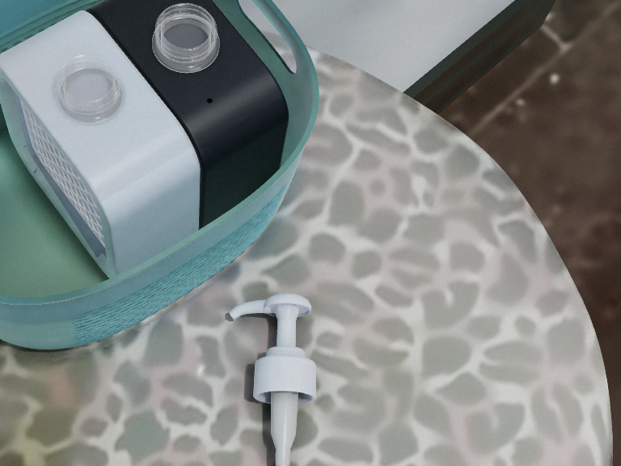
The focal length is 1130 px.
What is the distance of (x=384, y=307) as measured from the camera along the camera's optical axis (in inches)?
23.50

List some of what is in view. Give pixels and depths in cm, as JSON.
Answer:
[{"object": "white square dispenser", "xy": [130, 162], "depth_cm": 49.5}]

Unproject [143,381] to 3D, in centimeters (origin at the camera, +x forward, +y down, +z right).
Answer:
(56.7, 7.5, -8.4)

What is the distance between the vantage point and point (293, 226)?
2.000 feet

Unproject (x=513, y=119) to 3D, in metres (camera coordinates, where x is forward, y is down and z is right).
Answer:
(1.397, -0.141, 0.252)

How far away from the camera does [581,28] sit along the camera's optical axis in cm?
145.7

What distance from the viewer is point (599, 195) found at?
1371mm

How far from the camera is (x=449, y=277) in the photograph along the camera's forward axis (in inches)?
23.93

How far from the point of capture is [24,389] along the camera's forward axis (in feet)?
1.833

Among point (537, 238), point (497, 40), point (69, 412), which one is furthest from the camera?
point (497, 40)

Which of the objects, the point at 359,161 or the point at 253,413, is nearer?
the point at 253,413

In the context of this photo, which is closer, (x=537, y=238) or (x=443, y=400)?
(x=443, y=400)

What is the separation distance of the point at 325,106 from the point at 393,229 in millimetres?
83

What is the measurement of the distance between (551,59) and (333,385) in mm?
956

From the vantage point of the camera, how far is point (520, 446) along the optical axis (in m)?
0.575

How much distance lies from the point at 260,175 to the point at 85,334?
0.118m

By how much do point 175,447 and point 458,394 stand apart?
147 millimetres

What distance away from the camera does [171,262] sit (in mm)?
505
